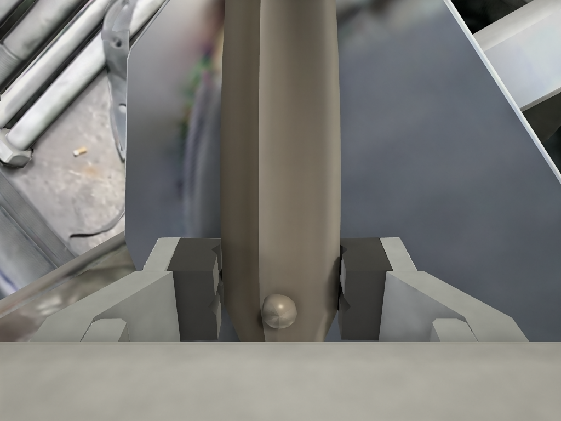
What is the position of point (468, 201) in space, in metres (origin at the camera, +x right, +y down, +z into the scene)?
(0.058, -0.003, 0.142)

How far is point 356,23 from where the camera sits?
4.99 inches

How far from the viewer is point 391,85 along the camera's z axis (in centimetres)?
13.2

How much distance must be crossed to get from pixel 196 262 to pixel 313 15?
0.054m

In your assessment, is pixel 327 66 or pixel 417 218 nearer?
pixel 327 66

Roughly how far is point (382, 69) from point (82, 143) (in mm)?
1014

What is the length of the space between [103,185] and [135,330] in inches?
41.01

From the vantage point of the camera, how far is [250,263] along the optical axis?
107 mm

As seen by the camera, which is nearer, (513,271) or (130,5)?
(513,271)

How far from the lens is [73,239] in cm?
110.3

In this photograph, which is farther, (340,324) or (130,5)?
(130,5)

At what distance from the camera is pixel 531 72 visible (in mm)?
188

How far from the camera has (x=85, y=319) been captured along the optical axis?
0.076m

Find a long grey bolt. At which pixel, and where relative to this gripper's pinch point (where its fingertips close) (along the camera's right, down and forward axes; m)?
[28,126], offset (-0.530, -0.188, 0.852)

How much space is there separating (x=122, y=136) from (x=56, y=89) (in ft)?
0.517

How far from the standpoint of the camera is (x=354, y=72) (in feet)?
0.430

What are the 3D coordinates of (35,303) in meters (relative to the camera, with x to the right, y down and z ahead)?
(-0.128, 0.049, 0.240)

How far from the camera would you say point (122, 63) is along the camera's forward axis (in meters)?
0.923
